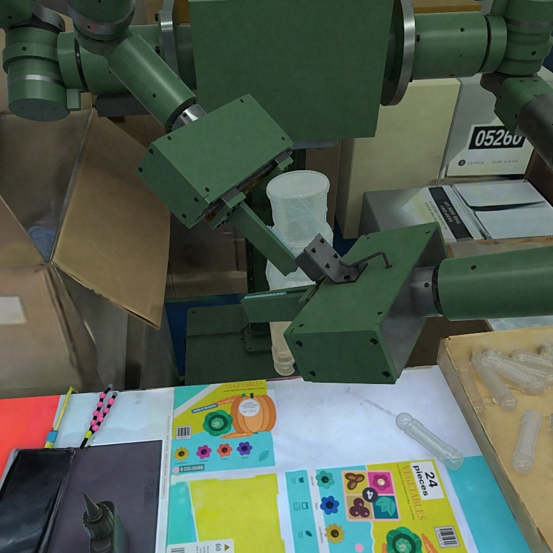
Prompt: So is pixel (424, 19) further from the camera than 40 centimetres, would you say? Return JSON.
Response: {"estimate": true}

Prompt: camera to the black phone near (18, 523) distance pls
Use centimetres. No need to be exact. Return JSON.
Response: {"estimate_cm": 58}

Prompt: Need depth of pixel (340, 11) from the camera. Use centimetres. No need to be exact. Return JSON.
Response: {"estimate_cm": 68}

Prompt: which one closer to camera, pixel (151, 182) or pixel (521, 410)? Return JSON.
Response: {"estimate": "pixel (151, 182)"}

